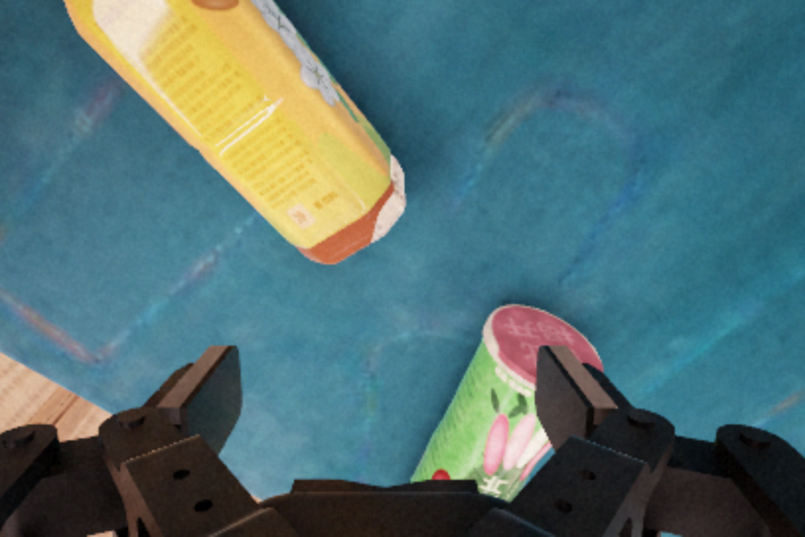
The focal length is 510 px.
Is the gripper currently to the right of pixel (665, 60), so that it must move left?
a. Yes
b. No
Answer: b
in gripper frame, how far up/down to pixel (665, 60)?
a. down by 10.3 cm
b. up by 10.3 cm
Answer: b
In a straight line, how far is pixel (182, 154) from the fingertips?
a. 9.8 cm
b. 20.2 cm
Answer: b
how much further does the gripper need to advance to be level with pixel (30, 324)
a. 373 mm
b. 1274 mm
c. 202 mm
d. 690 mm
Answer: c
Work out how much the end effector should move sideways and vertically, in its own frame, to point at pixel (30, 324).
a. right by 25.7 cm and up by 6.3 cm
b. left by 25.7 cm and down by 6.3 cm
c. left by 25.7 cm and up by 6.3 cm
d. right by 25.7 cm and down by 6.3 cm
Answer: b
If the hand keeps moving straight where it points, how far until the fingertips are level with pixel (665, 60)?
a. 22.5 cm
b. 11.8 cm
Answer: b
